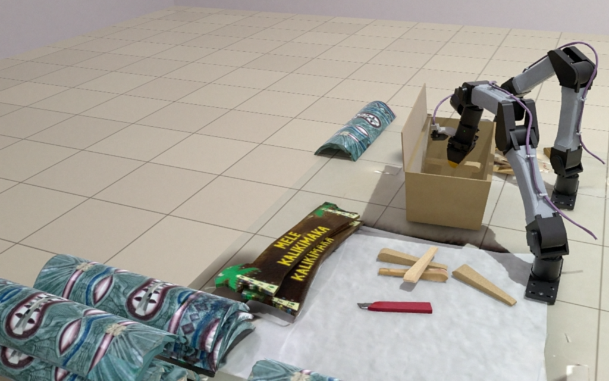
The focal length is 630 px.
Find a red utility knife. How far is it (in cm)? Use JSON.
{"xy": [374, 306], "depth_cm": 147.1}
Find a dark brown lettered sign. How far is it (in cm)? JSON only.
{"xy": [312, 228], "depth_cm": 173.1}
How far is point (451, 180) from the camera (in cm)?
163.9
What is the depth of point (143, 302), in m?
1.365
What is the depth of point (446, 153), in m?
2.068
